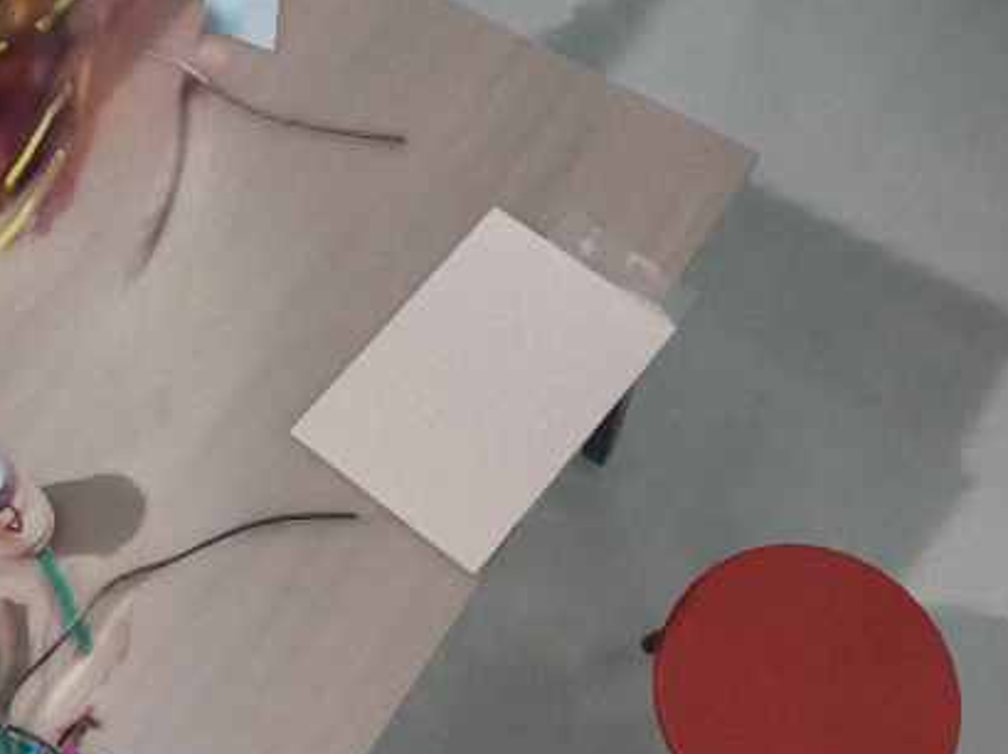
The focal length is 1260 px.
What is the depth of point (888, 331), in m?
1.974
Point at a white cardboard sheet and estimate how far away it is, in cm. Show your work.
Location: (508, 385)
Endpoints: (412, 296), (586, 438)
Size in the image = √((586 - 412)² + (438 - 296)²) = 225 px
Actual size ≈ 21.1 cm
Distance = focal length · actual size / size in the image = 1260 · 21.1 / 225 = 118.2 cm
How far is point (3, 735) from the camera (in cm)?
101.8
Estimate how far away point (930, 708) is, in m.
1.311
